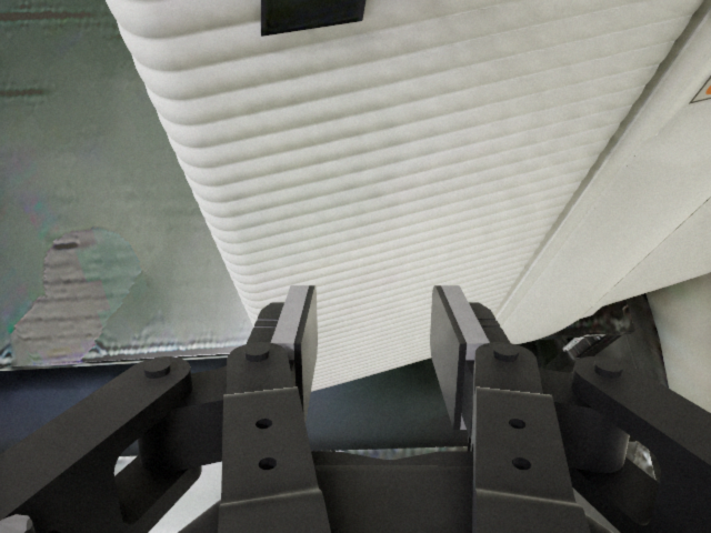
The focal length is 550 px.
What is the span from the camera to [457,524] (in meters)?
0.072

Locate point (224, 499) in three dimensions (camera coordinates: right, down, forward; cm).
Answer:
(-1.6, 2.9, 6.8)

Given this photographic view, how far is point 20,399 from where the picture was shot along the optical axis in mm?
555

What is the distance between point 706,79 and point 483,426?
0.139 m

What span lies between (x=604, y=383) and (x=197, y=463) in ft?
0.259

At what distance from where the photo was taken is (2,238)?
1.456 feet

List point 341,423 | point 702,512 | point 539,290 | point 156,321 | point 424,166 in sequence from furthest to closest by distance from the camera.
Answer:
1. point 341,423
2. point 156,321
3. point 539,290
4. point 424,166
5. point 702,512

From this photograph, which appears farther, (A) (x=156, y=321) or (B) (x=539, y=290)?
(A) (x=156, y=321)

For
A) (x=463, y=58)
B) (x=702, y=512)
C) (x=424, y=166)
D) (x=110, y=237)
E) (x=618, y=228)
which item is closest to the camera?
(x=702, y=512)

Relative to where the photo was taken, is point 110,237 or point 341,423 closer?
point 110,237

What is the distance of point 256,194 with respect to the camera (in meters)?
0.148

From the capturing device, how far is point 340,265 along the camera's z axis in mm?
200

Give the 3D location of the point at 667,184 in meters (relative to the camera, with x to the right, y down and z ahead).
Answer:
(0.114, -0.030, 0.202)

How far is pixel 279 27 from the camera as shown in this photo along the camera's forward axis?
10.1 cm

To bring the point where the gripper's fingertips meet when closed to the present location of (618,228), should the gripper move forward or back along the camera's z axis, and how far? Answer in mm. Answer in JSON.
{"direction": "forward", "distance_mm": 77}

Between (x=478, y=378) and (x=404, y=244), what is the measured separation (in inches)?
3.93

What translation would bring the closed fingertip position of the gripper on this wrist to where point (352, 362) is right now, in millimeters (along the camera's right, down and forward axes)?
(-7, 39, 166)

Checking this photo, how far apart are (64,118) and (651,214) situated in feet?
1.577

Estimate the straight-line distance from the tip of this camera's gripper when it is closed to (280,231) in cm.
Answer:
4.2

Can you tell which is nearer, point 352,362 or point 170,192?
point 352,362

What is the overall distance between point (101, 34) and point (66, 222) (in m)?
0.211

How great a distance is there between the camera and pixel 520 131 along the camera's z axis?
6.16 inches

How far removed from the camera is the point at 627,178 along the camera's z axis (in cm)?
19.5

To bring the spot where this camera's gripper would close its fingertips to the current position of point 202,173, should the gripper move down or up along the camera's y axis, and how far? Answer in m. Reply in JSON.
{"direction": "up", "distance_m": 0.039}

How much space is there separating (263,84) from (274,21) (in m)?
0.016

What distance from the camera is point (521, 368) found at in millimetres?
107

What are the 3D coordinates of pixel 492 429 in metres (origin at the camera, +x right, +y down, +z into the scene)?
(0.020, 0.024, 0.081)
